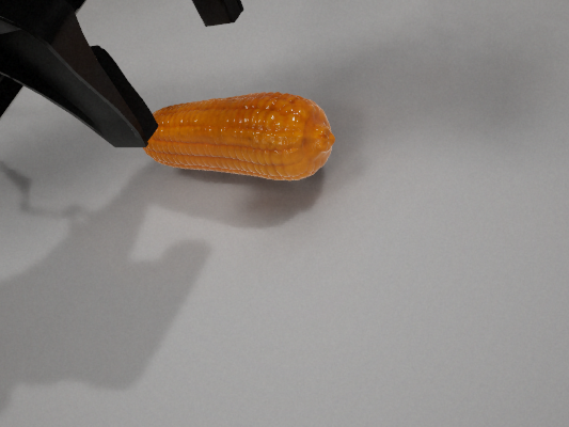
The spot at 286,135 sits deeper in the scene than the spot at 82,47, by 2.3 inches.
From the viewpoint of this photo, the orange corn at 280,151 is 8.7 inches away.
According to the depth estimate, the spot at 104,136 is 8.0 inches from the camera.
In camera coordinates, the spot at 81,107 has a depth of 7.5 inches.
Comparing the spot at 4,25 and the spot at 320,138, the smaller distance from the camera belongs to the spot at 4,25.
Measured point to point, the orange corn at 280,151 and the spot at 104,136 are 3.1 inches apart.
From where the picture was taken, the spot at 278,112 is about 8.7 inches away.
